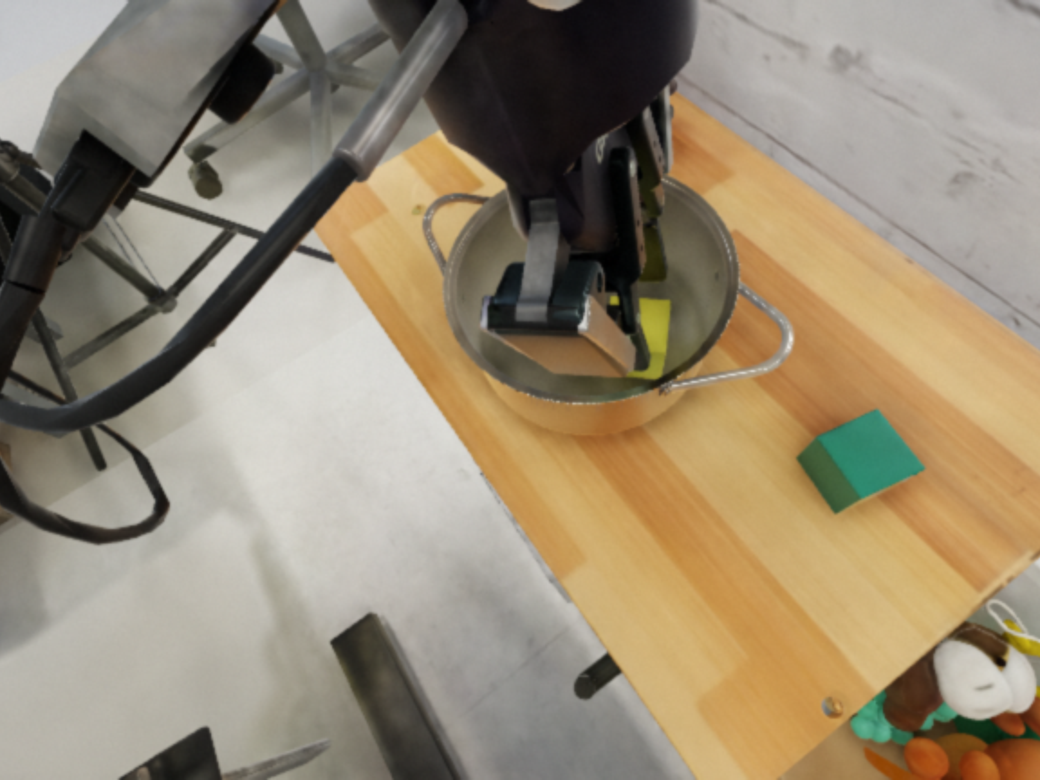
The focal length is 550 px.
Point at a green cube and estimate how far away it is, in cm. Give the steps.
Location: (853, 470)
Opposite edges: (841, 424), (876, 494)
Size in the image = √((876 − 841)² + (494 − 424)²) = 78 px
Real size ≈ 3.0 cm
Distance = focal length × real size / size in the image = 550 × 3.0 / 78 = 21.2 cm
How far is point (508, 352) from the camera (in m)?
0.302
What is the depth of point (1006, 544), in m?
0.230
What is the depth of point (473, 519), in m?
0.851
